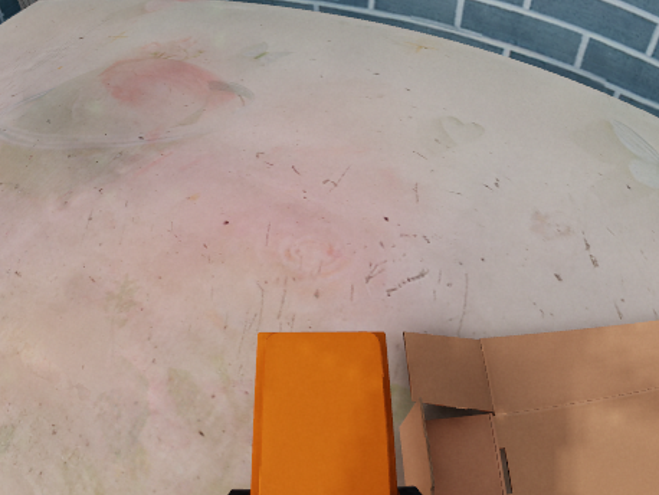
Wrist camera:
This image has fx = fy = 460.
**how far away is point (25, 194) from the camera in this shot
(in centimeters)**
In camera coordinates, point (25, 194) has a depth of 29.2 cm.

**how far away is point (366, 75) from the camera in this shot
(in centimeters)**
In camera coordinates, point (366, 75) has a depth of 37.2 cm.

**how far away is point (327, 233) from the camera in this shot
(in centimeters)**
In camera coordinates, point (327, 233) has a depth of 26.4 cm.

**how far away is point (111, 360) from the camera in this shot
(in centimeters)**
In camera coordinates, point (111, 360) has a depth of 21.3 cm.

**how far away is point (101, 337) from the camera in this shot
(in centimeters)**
In camera coordinates, point (101, 337) has a depth of 22.1 cm.

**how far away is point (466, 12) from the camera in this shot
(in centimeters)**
In camera coordinates, point (466, 12) has a depth of 39.8 cm.

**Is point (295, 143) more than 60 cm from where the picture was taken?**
no

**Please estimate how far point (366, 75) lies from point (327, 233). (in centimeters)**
Measured in 3D, the distance from point (366, 75) to point (327, 233) is 17.8 cm.

